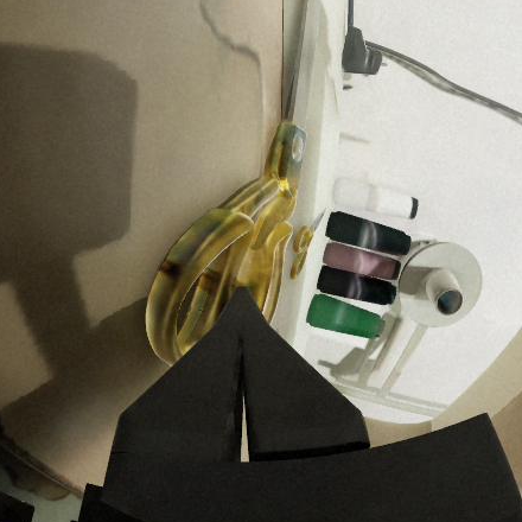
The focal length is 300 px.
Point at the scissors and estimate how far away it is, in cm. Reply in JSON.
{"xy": [229, 253], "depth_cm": 11.3}
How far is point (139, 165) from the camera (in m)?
0.076
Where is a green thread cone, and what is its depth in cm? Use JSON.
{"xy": [344, 318], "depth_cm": 41.0}
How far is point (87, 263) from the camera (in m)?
0.067
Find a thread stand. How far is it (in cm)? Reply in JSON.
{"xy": [414, 306], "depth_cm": 36.7}
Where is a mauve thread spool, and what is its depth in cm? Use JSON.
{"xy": [369, 259], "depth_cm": 39.9}
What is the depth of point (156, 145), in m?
0.080
